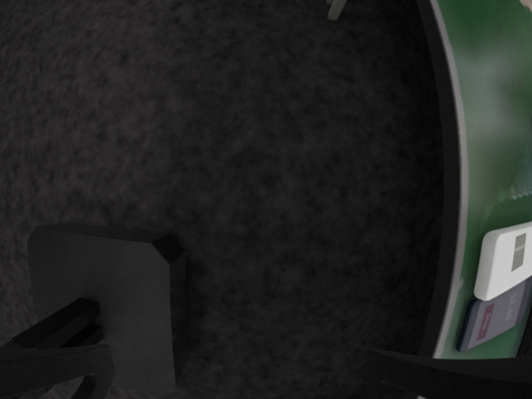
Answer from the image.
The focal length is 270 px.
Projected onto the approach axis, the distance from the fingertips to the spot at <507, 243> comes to 11.9 cm.
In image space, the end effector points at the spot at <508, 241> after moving up.
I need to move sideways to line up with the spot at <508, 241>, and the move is 30.6 cm to the right.
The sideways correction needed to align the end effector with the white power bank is 30.3 cm to the right.
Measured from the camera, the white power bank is 19.9 cm away.
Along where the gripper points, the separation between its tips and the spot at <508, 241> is 11.9 cm.
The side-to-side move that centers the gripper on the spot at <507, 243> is 30.3 cm to the right.
